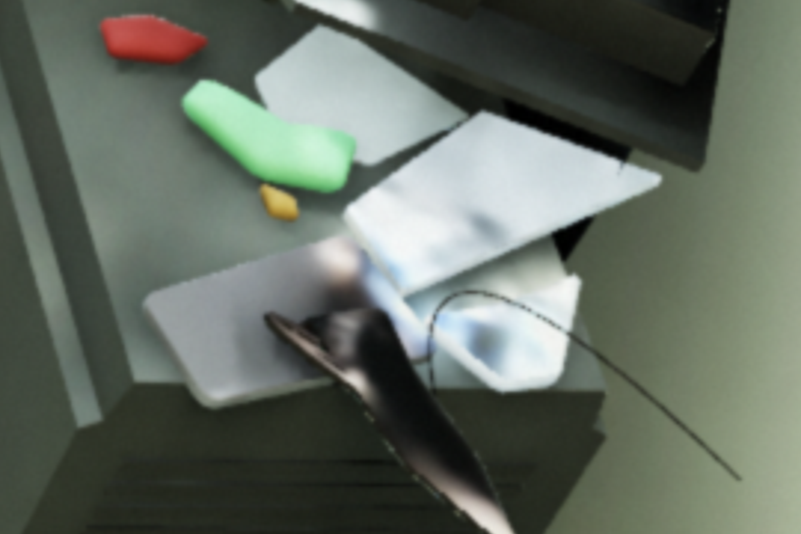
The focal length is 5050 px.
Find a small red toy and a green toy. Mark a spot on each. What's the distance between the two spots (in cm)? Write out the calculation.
Small red toy: pixel (140, 40), depth ≈ 247.3 cm
Green toy: pixel (295, 164), depth ≈ 244.7 cm
Gap in the image plane ≈ 9.7 cm
Depth gap = 247.3 − 244.7 = 2.6 cm
Total distance = √(gap in the image plane² + depth gap²) = √(9.7² + 2.6²) = 10.0 cm
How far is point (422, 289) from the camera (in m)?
2.445
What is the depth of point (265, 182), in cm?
245.5
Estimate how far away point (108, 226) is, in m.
2.398
